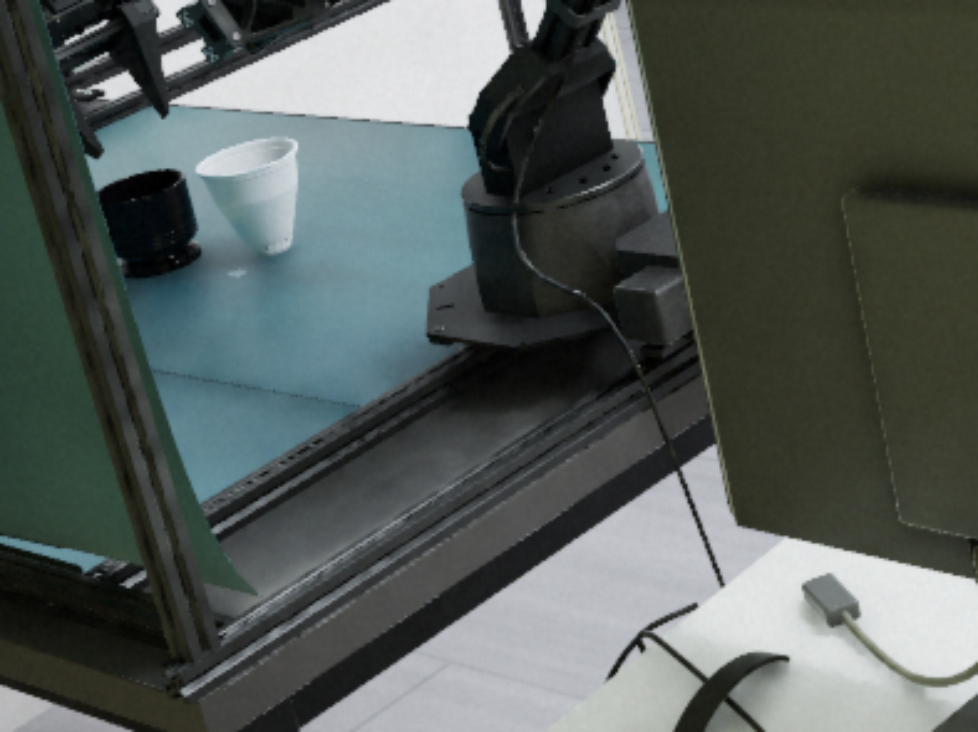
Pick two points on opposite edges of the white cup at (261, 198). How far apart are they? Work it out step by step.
Actual size ~ 6.3 cm
Edges: (213, 198), (295, 198)
Apparent size = 295 - 213 = 82 px
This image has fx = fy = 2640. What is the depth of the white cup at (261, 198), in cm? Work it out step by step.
Depth = focal length * actual size / apparent size = 2640 * 6.3 / 82 = 202.8 cm
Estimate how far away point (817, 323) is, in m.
1.243
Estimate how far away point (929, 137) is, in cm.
115.3
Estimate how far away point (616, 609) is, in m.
2.981
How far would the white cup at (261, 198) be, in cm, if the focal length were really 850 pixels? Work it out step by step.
Depth = focal length * actual size / apparent size = 850 * 6.3 / 82 = 65.3 cm
